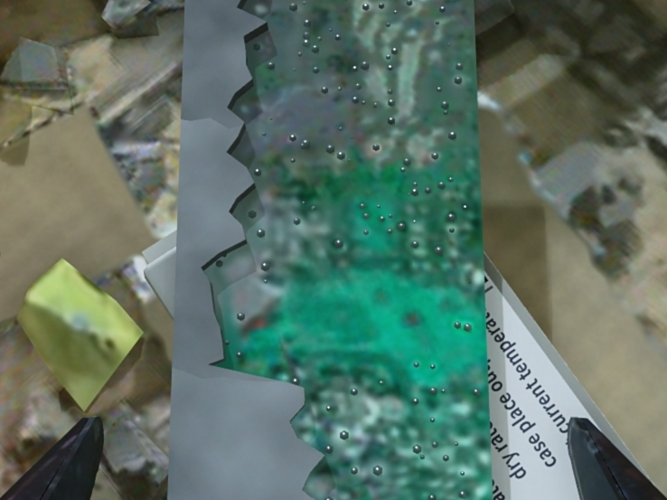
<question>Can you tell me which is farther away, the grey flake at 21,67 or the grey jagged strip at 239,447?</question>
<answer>grey flake</answer>
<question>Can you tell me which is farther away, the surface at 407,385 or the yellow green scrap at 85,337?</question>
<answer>yellow green scrap at 85,337</answer>
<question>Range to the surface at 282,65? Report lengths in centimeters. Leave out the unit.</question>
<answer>18.5</answer>
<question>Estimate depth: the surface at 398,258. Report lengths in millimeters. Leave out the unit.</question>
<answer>175</answer>
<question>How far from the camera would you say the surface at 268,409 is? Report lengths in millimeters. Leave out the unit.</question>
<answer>164</answer>
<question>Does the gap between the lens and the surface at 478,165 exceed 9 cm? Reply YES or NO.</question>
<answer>YES.</answer>
